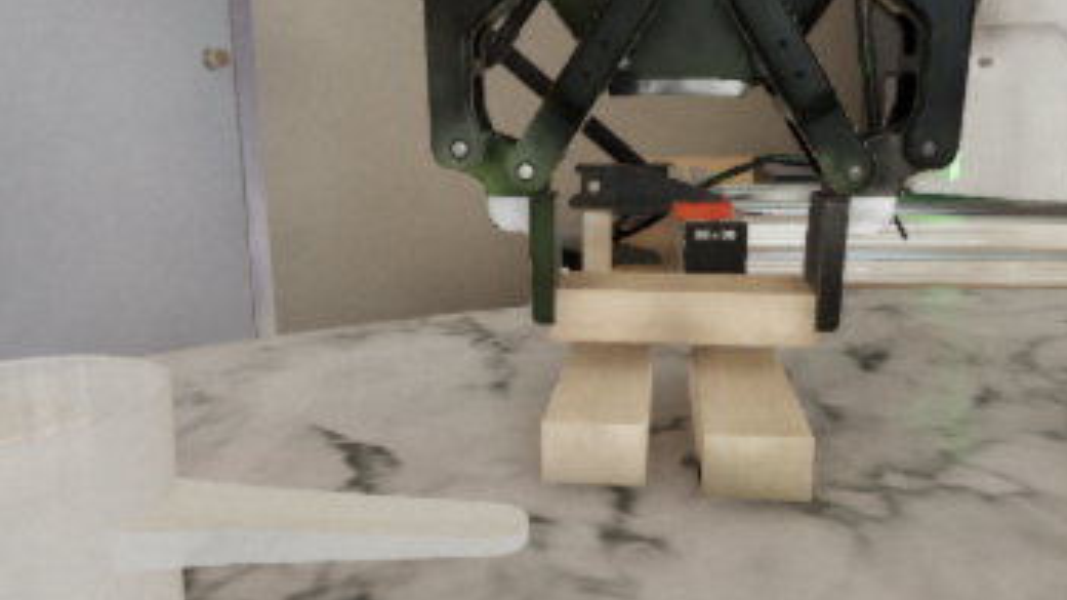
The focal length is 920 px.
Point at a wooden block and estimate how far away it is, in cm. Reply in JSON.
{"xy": [764, 453], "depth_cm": 20.7}
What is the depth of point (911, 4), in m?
0.229
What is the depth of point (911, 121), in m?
0.237
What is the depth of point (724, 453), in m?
0.208
